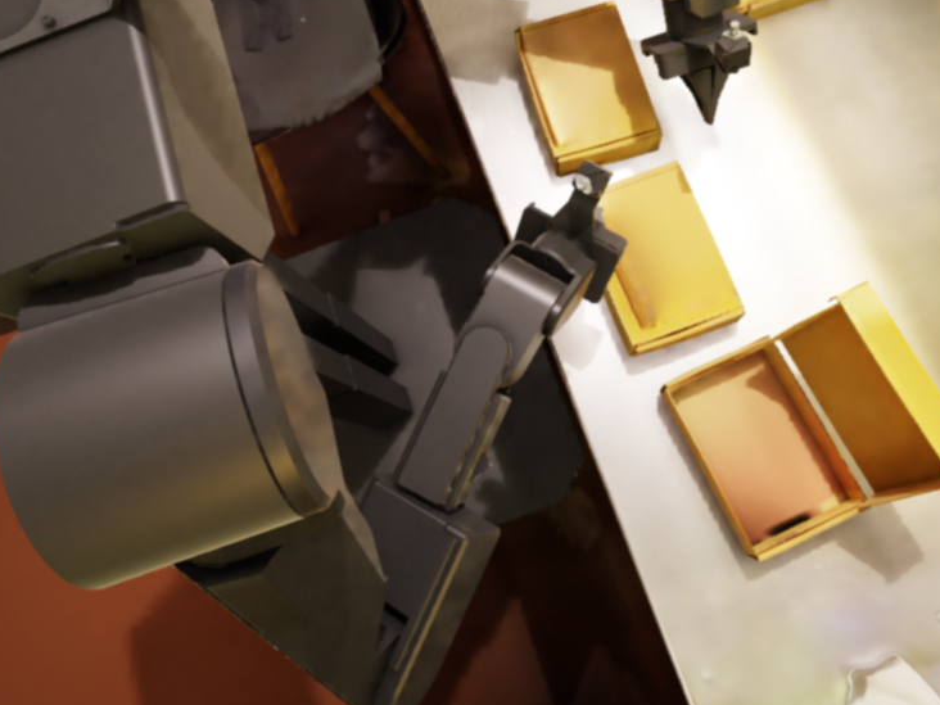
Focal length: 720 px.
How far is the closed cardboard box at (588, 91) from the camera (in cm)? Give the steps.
Actual size ≈ 19.2 cm
Opposite edges: (565, 14), (610, 163)
Size in the image = √((610 − 565)² + (163 − 14)²) = 156 px
Distance = focal length × actual size / size in the image = 720 × 19.2 / 156 = 88.6 cm
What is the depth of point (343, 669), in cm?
48.9
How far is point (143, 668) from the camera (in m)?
1.476
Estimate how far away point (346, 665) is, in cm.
49.0
